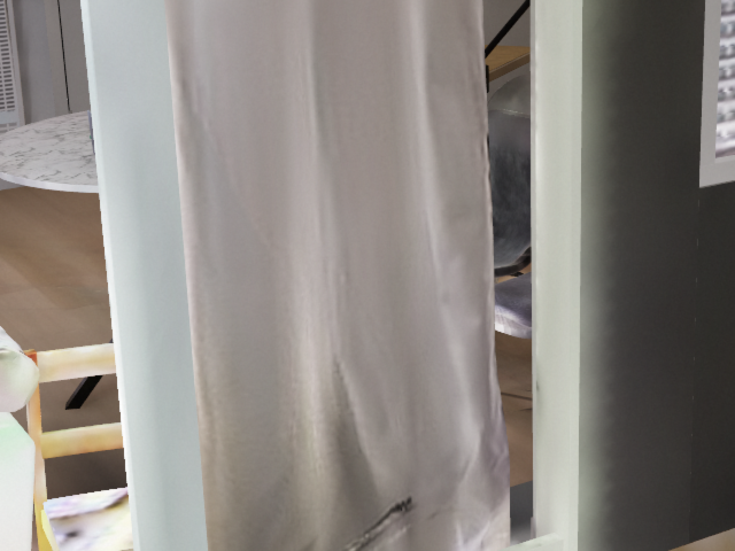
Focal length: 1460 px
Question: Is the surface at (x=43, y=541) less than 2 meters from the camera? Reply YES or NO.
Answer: NO

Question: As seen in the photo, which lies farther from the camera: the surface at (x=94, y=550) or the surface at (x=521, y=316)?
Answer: I'd go with the surface at (x=521, y=316).

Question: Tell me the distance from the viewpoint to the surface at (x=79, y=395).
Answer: Approximately 4.14 meters.

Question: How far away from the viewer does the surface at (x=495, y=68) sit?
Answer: 5.03 meters from the camera.

